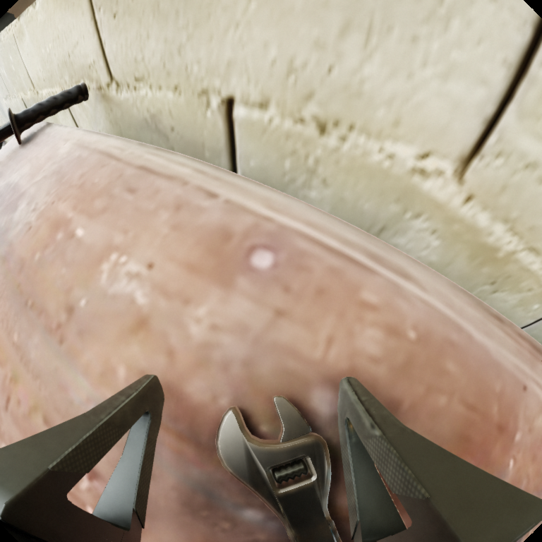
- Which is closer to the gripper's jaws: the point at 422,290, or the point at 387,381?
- The point at 387,381.
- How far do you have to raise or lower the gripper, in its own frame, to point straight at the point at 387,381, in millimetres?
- 13 mm down.
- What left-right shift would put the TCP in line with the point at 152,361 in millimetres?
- 46 mm to the left.
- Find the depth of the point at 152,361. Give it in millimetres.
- About 104 mm.
